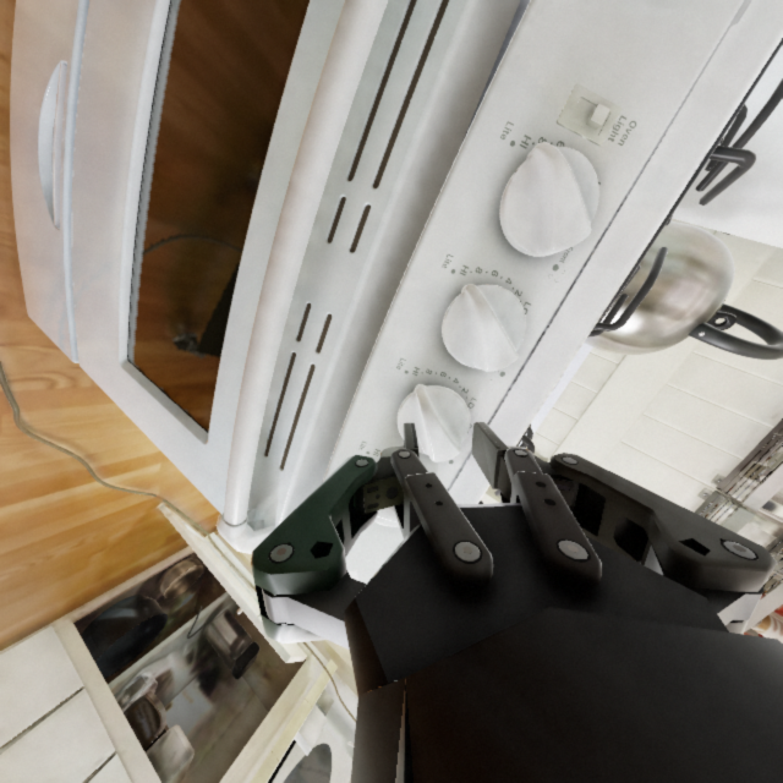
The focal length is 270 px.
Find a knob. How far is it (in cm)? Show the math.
Pixel: (545, 223)
Edge pixels: (504, 189), (595, 213)
Apparent size = √((595 - 504)² + (213 - 189)²) = 94 px
Actual size ≈ 5.1 cm
Depth = focal length · actual size / apparent size = 270 · 5.1 / 94 = 14.6 cm
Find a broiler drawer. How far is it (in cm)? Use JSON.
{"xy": [49, 93], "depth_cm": 36.1}
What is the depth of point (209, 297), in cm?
28.2
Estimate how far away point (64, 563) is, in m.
0.90
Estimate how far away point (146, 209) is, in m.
0.31
